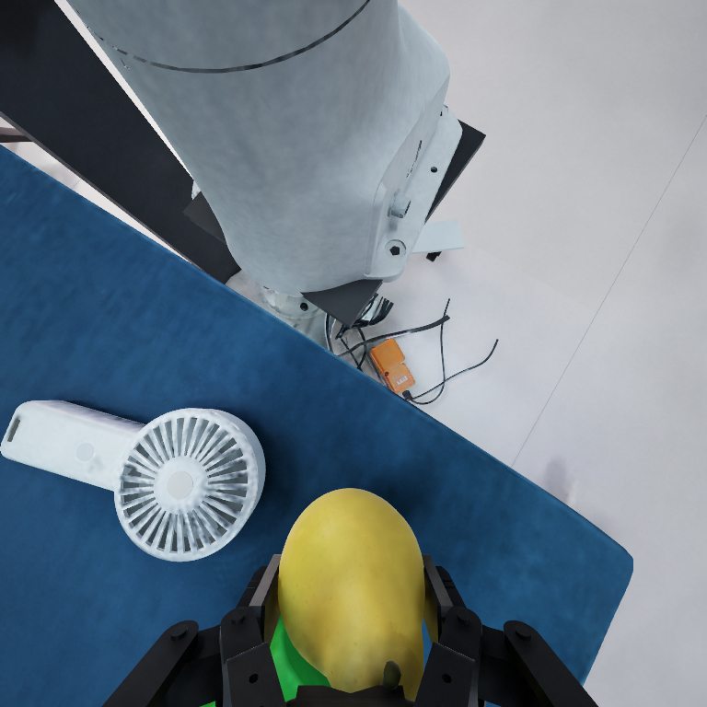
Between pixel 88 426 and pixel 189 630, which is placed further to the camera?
pixel 88 426

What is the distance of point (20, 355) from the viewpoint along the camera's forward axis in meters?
0.214

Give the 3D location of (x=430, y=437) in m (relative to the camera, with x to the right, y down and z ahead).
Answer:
(0.058, 0.063, 0.199)

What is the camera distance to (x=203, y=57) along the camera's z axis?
75 millimetres

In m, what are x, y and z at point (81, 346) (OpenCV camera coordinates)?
(-0.220, -0.006, 0.214)

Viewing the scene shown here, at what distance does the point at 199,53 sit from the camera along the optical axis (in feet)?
0.242

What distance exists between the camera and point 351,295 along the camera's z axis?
8.17 inches

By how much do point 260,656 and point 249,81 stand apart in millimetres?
174

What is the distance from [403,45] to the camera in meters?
0.122

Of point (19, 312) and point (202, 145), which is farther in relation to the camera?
point (19, 312)

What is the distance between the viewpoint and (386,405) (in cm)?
20.3

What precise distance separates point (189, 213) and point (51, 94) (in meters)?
0.364

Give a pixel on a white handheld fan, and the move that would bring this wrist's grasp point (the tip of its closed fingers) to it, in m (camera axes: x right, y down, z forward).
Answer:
(188, 504), offset (-0.102, -0.023, 0.024)

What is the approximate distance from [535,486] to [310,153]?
0.249m

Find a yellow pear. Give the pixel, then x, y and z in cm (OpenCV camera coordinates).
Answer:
[332,582], at (-0.8, 9.1, 10.6)

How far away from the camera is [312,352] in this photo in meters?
0.210

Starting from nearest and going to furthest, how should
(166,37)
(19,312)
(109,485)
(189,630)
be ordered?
1. (166,37)
2. (189,630)
3. (109,485)
4. (19,312)

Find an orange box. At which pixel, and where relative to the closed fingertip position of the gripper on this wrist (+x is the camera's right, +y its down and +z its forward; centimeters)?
(392,354), offset (12.8, -11.3, 72.2)

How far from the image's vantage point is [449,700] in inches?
2.71

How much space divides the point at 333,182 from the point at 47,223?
280 millimetres
